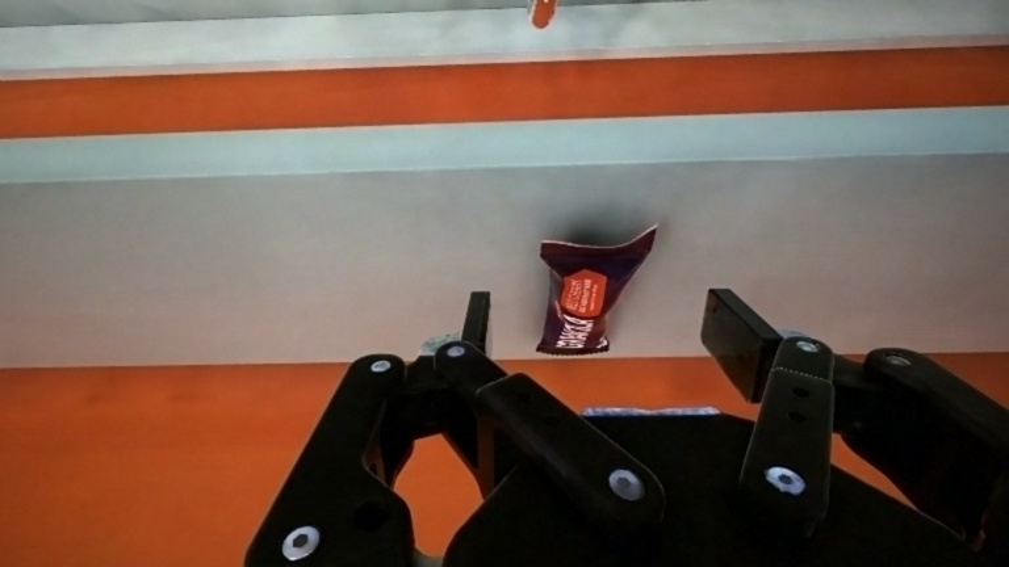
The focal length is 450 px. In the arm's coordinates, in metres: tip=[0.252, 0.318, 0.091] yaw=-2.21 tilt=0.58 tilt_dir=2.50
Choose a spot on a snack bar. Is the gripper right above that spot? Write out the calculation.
Snack bar: at (590, 293)
Spot straight below the gripper: (584, 247)
Error right in the image: about 0.007 m
Error up in the image: about -0.037 m
Image right, in the arm's axes = (cos(yaw), sin(yaw)) = (cos(-2.21), sin(-2.21)) = (-0.597, -0.803)
Image up, in the arm's axes = (-sin(yaw), cos(yaw)) = (0.803, -0.597)
Move = error right * image right + error up * image up = 0.007 * (-0.597, -0.803) + (-0.037) * (0.803, -0.597) = (-0.034, 0.016) m
Goal = tip + move = (0.252, 0.318) + (-0.034, 0.016) = (0.218, 0.334) m
Distance to move = sqrt((-0.034)^2 + 0.016^2) = 0.038 m
Lined up (within 0.02 m)? 0.038 >= 0.02, so no
